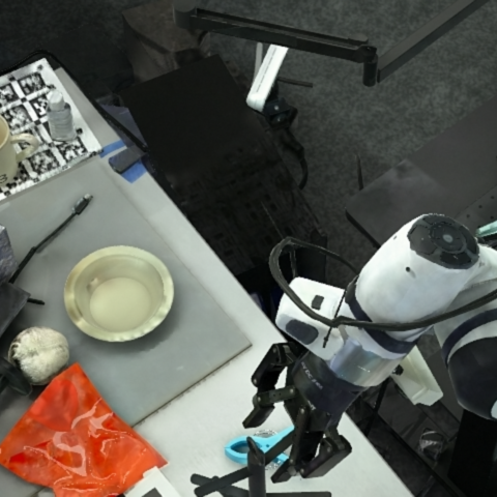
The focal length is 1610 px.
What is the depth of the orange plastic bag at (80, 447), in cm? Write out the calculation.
Actual size ≈ 14.0 cm
Edges: (40, 484), (116, 415)
Apparent size = √((116 - 40)² + (484 - 415)²) = 103 px
Depth = focal length × actual size / apparent size = 1610 × 14.0 / 103 = 218.8 cm
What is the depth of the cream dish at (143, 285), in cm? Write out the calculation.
Actual size ≈ 15.7 cm
Edges: (64, 293), (173, 293)
Apparent size = 173 - 64 = 109 px
Depth = focal length × actual size / apparent size = 1610 × 15.7 / 109 = 231.9 cm
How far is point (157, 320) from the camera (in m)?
2.31
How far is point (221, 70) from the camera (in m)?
2.98
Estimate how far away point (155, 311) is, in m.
2.33
